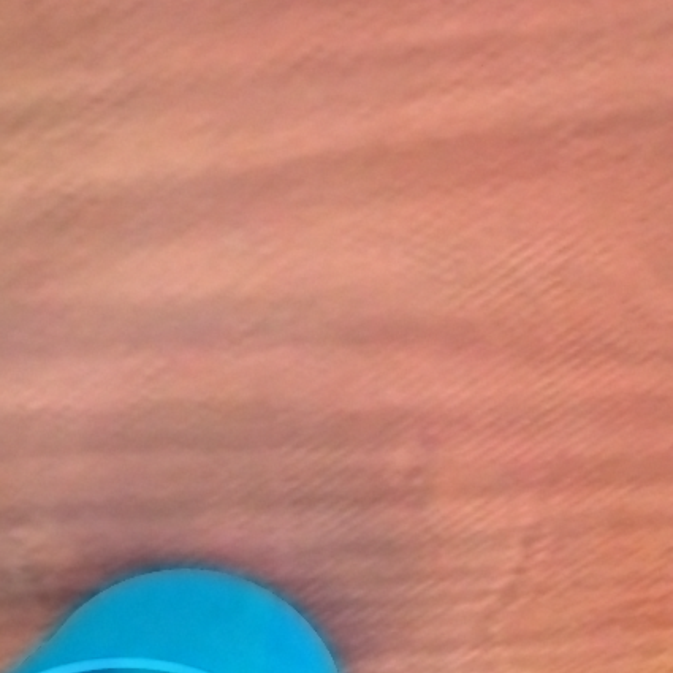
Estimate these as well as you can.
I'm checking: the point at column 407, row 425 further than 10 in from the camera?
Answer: no
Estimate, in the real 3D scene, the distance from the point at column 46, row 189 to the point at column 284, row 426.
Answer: 1.9 in
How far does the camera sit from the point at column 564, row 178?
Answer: 7.7 in
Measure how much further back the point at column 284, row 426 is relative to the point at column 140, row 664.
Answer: 1.4 in
